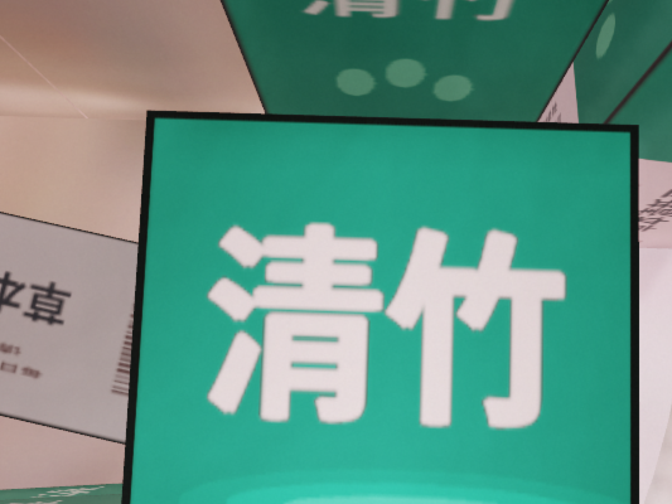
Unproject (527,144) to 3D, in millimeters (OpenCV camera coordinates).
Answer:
(21, -12, 114)

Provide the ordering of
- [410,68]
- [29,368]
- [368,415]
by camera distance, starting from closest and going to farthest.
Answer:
[368,415]
[410,68]
[29,368]

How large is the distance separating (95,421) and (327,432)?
0.615ft

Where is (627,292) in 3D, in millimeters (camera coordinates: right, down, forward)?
(31, 4, 112)

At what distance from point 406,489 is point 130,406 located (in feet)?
0.098

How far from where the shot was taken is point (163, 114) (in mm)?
116

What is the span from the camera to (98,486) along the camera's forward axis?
319mm

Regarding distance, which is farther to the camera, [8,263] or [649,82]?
[8,263]

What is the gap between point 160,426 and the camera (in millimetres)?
112

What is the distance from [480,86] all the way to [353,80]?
22mm

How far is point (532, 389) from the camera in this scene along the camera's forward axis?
0.364ft

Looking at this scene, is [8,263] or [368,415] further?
[8,263]

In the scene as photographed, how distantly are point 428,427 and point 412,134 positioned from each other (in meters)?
0.031

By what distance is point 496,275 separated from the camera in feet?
0.369

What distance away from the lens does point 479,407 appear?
0.364ft

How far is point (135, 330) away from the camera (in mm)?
113

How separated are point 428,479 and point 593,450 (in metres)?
0.017

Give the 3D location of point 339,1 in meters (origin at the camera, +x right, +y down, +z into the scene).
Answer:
(0.001, -0.035, 0.147)

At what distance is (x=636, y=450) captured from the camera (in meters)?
0.110

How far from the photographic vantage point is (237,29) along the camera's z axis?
16.1cm

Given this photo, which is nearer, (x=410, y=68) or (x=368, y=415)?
(x=368, y=415)

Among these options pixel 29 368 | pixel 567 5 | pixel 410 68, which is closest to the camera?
pixel 567 5
